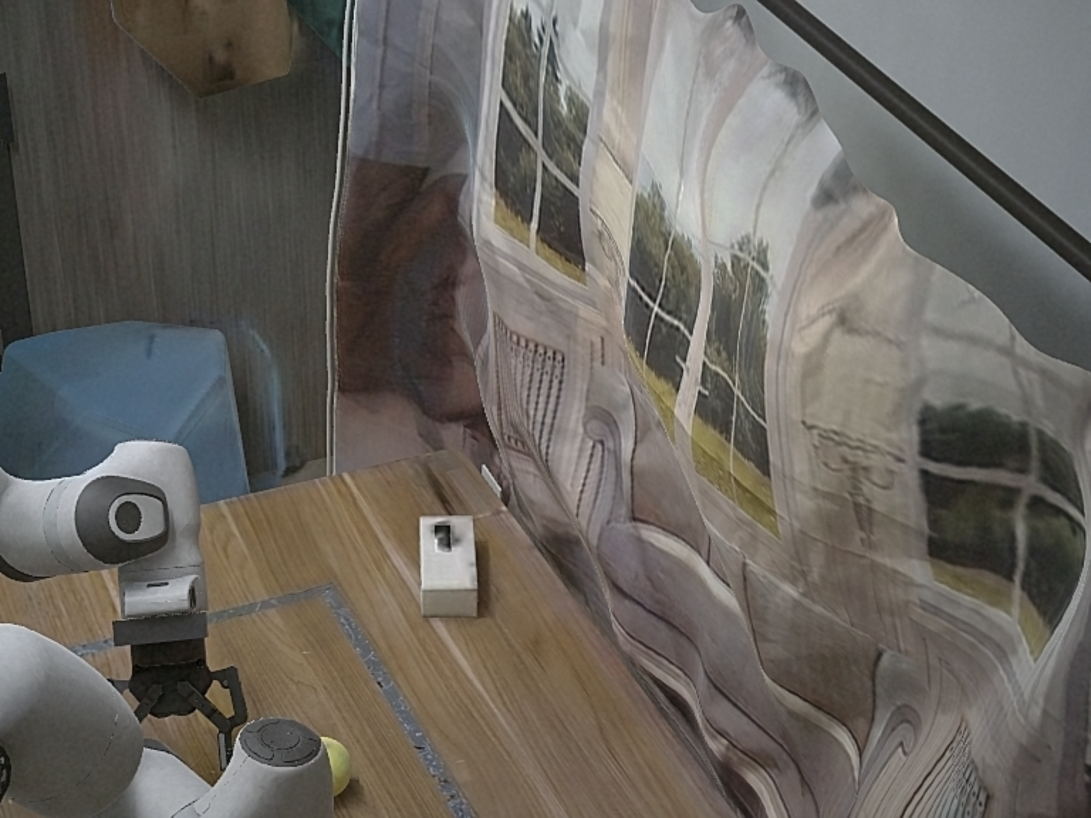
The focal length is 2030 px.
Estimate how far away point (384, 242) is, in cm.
267.2
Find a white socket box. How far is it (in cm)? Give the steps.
Position in the image: (456, 555)
Edge pixels: (420, 567), (475, 566)
Apparent size = √((475 − 420)² + (567 − 566)²) = 55 px
Physical size ≈ 6.6 cm
Depth = focal length × physical size ÷ apparent size = 2030 × 6.6 ÷ 55 = 243.6 cm
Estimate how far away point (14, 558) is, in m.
2.014
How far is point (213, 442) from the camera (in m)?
3.613
